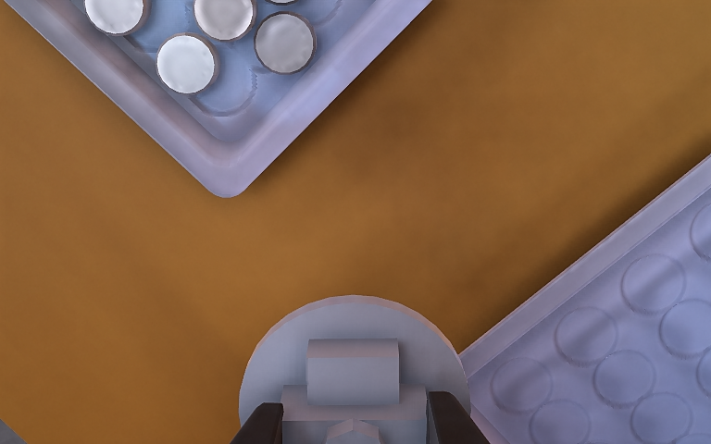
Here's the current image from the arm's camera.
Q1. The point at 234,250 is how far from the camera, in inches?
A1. 7.2 in

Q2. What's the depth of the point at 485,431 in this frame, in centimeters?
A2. 17.4 cm

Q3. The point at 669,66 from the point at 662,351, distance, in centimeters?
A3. 5.7 cm

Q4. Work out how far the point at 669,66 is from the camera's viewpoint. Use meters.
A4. 0.171 m

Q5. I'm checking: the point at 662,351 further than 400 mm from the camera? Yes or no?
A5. No

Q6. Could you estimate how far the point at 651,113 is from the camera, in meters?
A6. 0.174 m

